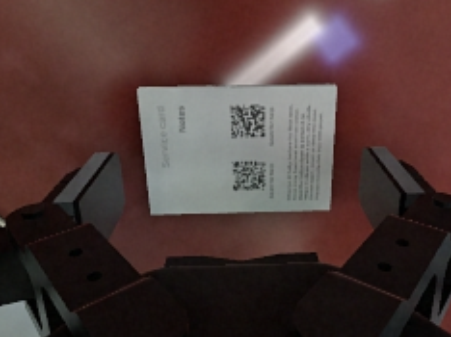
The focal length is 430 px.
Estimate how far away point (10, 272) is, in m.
0.099
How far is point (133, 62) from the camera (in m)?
0.154
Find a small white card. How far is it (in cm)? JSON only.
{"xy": [203, 155], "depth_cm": 16.2}
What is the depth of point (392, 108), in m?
0.163
